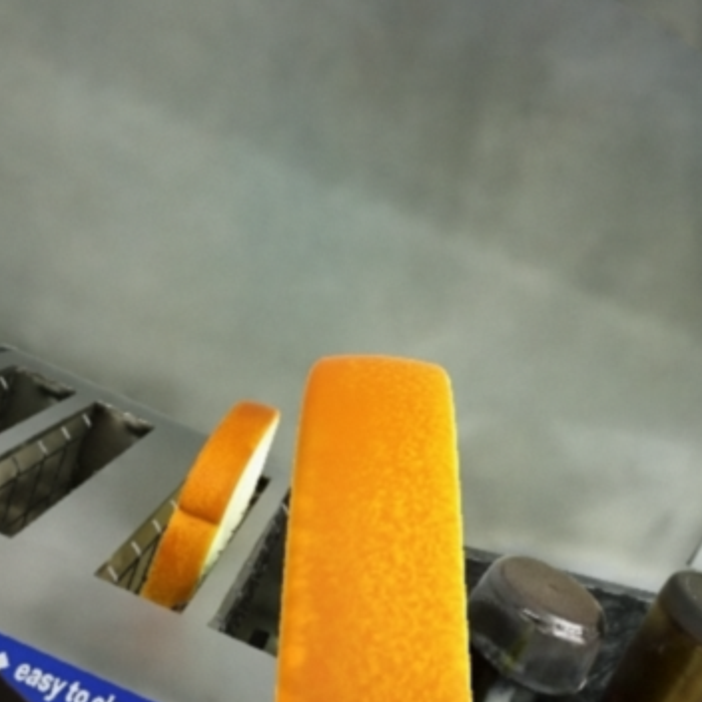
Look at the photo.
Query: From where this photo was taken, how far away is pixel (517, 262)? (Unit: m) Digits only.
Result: 0.531
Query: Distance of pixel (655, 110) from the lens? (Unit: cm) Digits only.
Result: 51.2
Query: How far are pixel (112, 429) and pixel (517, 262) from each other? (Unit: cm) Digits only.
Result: 29.5
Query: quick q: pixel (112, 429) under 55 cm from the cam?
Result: yes
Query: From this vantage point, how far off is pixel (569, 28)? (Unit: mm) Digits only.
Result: 482
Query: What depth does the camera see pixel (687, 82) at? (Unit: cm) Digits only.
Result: 51.0
